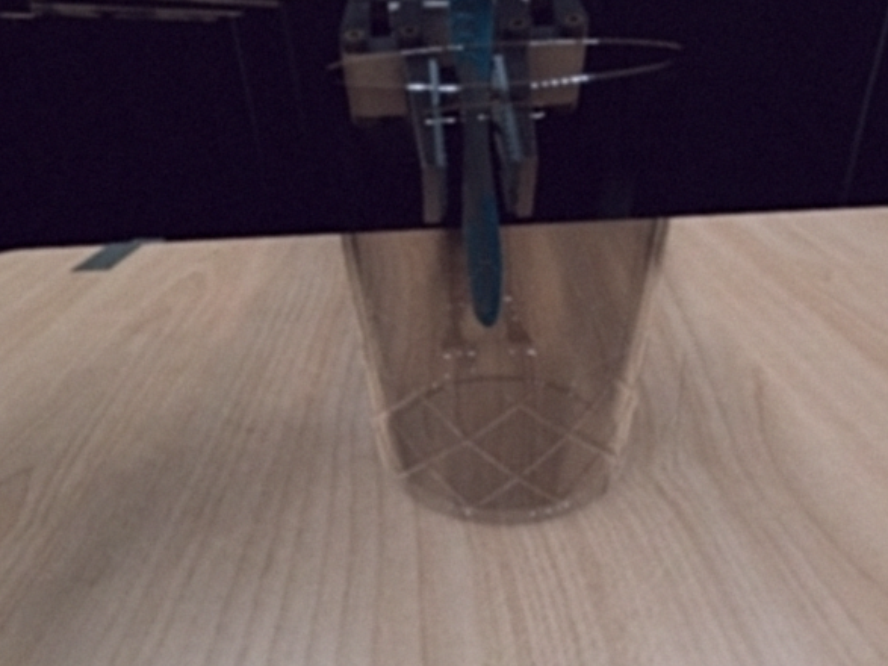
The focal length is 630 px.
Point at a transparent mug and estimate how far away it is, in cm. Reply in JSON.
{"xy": [521, 188], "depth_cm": 10.8}
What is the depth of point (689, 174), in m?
1.150
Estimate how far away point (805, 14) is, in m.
1.027
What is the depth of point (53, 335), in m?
0.261
